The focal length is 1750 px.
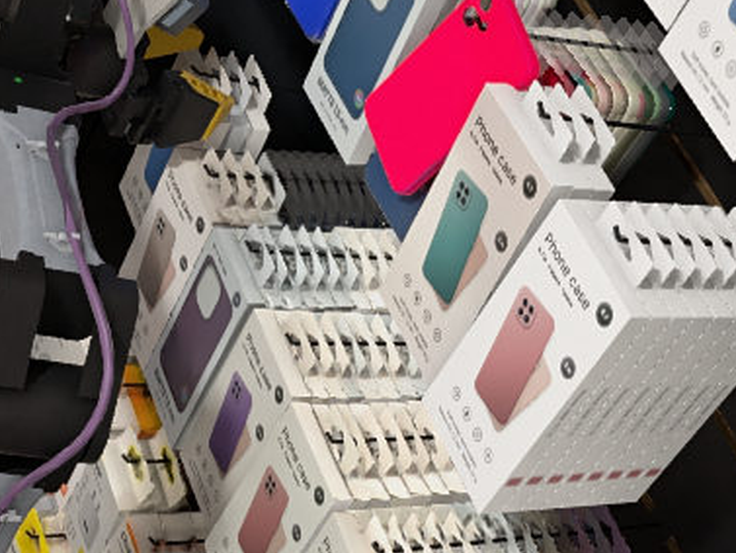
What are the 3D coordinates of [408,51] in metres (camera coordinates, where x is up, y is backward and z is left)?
(0.152, -1.185, -0.028)

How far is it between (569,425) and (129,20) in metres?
0.452

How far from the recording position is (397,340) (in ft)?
4.417

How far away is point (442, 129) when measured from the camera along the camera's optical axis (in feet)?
3.738

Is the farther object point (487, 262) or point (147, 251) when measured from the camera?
point (147, 251)

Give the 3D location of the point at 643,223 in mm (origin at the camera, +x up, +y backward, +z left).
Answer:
(30, -1007, -159)

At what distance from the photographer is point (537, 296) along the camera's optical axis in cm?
103.6

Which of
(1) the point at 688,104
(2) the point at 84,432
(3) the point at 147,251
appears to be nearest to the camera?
(2) the point at 84,432

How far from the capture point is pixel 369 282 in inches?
53.94

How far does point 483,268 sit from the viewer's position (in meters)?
1.087

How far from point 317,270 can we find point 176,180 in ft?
0.489

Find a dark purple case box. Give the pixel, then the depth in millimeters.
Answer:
(202,342), 1375 millimeters

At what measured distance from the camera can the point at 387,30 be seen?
3.930ft

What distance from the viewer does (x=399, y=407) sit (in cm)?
130.1

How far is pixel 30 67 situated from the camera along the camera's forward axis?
127.9 cm

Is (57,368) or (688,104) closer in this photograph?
(57,368)

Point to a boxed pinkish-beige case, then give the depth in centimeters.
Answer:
[166,215], 142.5 centimeters

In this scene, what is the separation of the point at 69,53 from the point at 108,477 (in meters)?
0.401

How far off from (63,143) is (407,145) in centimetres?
23.9
